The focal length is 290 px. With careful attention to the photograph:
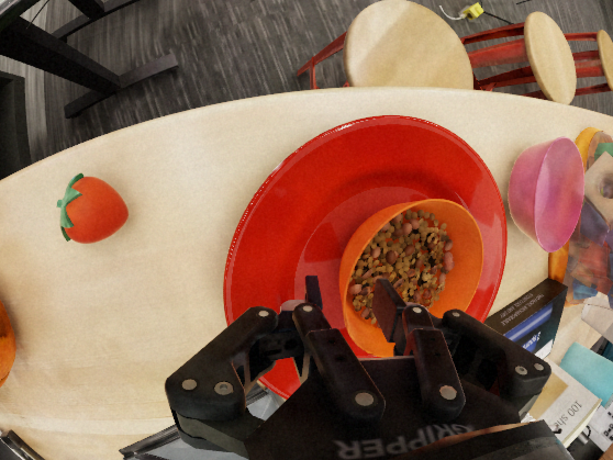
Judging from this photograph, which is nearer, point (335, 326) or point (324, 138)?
point (324, 138)

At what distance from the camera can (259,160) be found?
0.188m

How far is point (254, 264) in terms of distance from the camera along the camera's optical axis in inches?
7.19

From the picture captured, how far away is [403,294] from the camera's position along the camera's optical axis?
220 millimetres

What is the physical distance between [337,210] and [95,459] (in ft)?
1.461

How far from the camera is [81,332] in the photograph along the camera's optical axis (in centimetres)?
18.5

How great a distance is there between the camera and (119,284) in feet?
0.607

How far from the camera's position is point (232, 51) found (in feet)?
3.295

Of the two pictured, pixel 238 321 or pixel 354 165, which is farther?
pixel 354 165

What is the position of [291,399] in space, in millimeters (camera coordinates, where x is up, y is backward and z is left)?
(-47, -71, 4)

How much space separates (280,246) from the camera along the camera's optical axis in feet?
0.618

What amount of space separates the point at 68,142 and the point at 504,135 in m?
1.466

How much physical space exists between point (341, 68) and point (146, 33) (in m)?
0.868

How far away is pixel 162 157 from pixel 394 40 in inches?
20.95

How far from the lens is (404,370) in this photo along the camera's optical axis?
8.4 centimetres

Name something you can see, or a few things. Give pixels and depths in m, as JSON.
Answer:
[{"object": "pink container", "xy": [542, 182], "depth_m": 0.254}, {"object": "stool", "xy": [548, 63], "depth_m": 0.567}]

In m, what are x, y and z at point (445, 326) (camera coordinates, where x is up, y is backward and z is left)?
(-0.043, -0.115, -0.063)

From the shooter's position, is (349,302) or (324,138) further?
(349,302)
